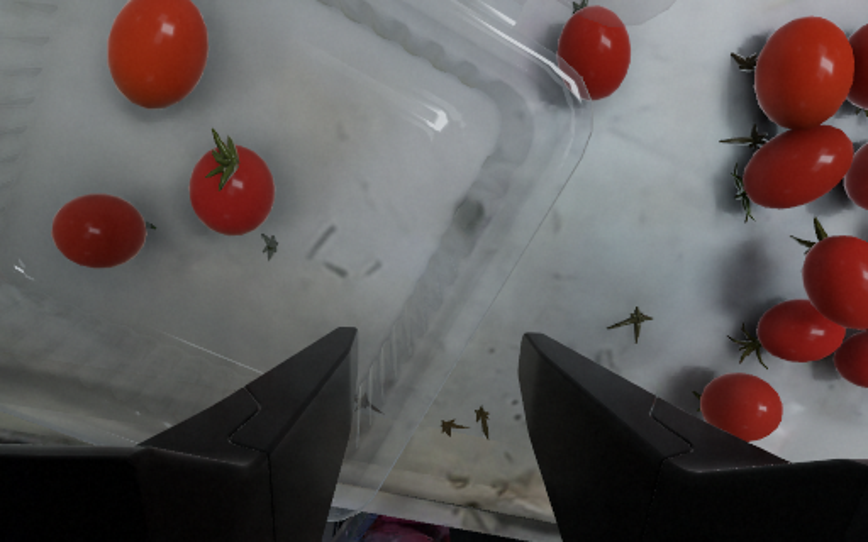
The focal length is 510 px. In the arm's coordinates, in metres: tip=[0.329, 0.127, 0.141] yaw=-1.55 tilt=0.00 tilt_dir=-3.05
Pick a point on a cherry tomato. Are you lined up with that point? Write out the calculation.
Cherry tomato: pixel (787, 336)
Spot straight below the gripper: (427, 234)
Gap right in the picture ≈ 0.137 m
Gap up in the picture ≈ -0.029 m
Picture right, in the arm's axes = (cos(yaw), sin(yaw)) = (cos(-1.55), sin(-1.55)) = (0.021, -1.000)
Picture up, in the arm's axes = (-sin(yaw), cos(yaw)) = (1.000, 0.021)
Move = gap right × picture right + gap up × picture up = 0.137 × (0.021, -1.000) + (-0.029) × (1.000, 0.021) = (-0.026, -0.138) m
New position = tip + move = (0.329, 0.127) + (-0.026, -0.138) = (0.303, -0.011) m
Distance to move = √((-0.026)² + (-0.138)²) = 0.140 m
Lined up (within 0.02 m)? 0.140 ≥ 0.02, so no
